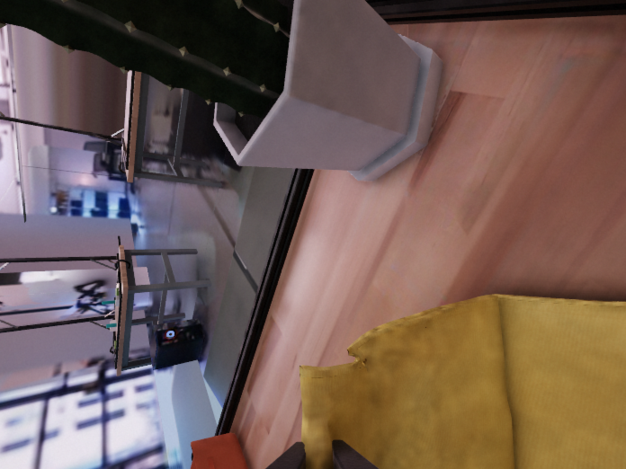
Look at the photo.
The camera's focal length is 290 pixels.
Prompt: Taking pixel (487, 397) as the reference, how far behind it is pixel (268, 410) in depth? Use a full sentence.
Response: Subtracting the depth of pixel (487, 397) from that of pixel (268, 410) gives 0.279 m.

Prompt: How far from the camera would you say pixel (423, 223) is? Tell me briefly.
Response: Measured from the camera, pixel (423, 223) is 0.241 m away.

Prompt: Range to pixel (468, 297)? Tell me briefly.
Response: The camera's distance to pixel (468, 297) comes out to 0.211 m.

